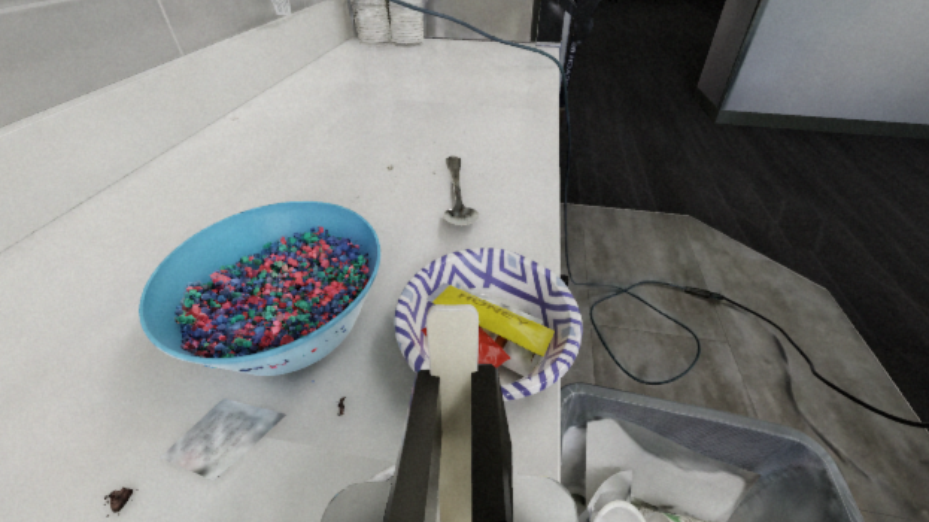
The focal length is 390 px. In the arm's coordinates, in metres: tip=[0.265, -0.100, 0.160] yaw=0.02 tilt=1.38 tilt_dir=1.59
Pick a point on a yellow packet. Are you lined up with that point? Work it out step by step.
Yellow packet: pixel (504, 319)
Where the gripper would land if lowered straight down: below the picture
Error right in the picture ≈ 0.031 m
Error up in the picture ≈ 0.148 m
Picture right, in the arm's axes = (cos(yaw), sin(yaw)) = (cos(0.02), sin(0.02)) = (1.000, 0.020)
Picture up, in the arm's axes = (-sin(yaw), cos(yaw)) = (-0.020, 1.000)
Move = error right × picture right + error up × picture up = 0.031 × (1.000, 0.020) + 0.148 × (-0.020, 1.000) = (0.028, 0.149) m
Goal = tip + move = (0.265, -0.100) + (0.028, 0.149) = (0.293, 0.049) m
Length of the move = √(0.028² + 0.149²) = 0.152 m
Lined up (within 0.02 m)? 0.152 ≥ 0.02, so no
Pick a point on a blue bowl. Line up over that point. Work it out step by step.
Blue bowl: pixel (224, 251)
Where the gripper would land if lowered straight down: below the picture
Error right in the picture ≈ -0.223 m
Error up in the picture ≈ 0.211 m
Picture right, in the arm's axes = (cos(yaw), sin(yaw)) = (cos(0.02), sin(0.02)) = (1.000, 0.020)
Picture up, in the arm's axes = (-sin(yaw), cos(yaw)) = (-0.020, 1.000)
Move = error right × picture right + error up × picture up = -0.223 × (1.000, 0.020) + 0.211 × (-0.020, 1.000) = (-0.227, 0.207) m
Goal = tip + move = (0.265, -0.100) + (-0.227, 0.207) = (0.038, 0.107) m
Length of the move = √((-0.227)² + 0.207²) = 0.307 m
Lined up before moving (within 0.02 m)? 0.307 ≥ 0.02, so no
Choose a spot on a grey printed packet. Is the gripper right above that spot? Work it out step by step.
Grey printed packet: pixel (227, 430)
Where the gripper would land if lowered straight down: below the picture
Error right in the picture ≈ -0.167 m
Error up in the picture ≈ 0.071 m
Picture right, in the arm's axes = (cos(yaw), sin(yaw)) = (cos(0.02), sin(0.02)) = (1.000, 0.020)
Picture up, in the arm's axes = (-sin(yaw), cos(yaw)) = (-0.020, 1.000)
Move = error right × picture right + error up × picture up = -0.167 × (1.000, 0.020) + 0.071 × (-0.020, 1.000) = (-0.168, 0.068) m
Goal = tip + move = (0.265, -0.100) + (-0.168, 0.068) = (0.097, -0.032) m
Length of the move = √((-0.168)² + 0.068²) = 0.181 m
Lined up (within 0.02 m)? 0.181 ≥ 0.02, so no
